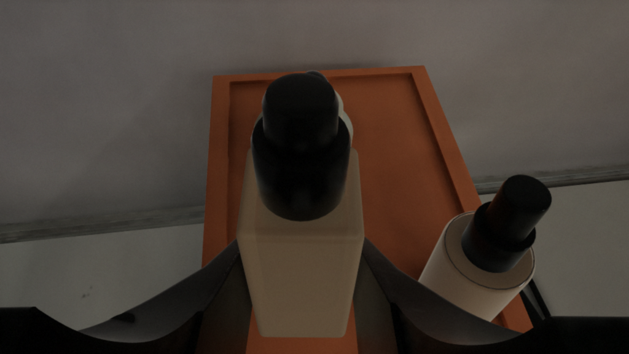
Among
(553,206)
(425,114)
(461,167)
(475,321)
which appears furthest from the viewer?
(553,206)

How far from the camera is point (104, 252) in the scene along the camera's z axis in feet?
1.562

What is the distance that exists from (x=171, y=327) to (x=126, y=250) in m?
0.453

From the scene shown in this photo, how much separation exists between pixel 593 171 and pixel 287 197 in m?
0.626

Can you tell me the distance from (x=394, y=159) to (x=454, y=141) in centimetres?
4.4

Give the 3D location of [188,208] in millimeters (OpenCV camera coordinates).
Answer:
(-156, 39, 536)

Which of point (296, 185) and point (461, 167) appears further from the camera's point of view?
point (461, 167)

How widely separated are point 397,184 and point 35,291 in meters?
0.401

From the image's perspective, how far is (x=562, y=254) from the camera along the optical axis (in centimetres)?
48.8

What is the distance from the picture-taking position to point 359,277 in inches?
4.91

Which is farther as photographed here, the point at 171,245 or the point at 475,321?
the point at 171,245

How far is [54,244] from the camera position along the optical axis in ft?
1.577

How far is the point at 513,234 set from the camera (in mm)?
149

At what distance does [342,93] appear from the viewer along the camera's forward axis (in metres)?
0.319

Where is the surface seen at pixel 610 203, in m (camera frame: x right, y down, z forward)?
(0.365, 0.032, 0.534)

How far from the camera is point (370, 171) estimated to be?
0.274m

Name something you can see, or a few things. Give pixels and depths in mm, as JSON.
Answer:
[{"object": "beige foundation bottle", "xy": [294, 224], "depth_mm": 107}]

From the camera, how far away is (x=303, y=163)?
0.306 ft
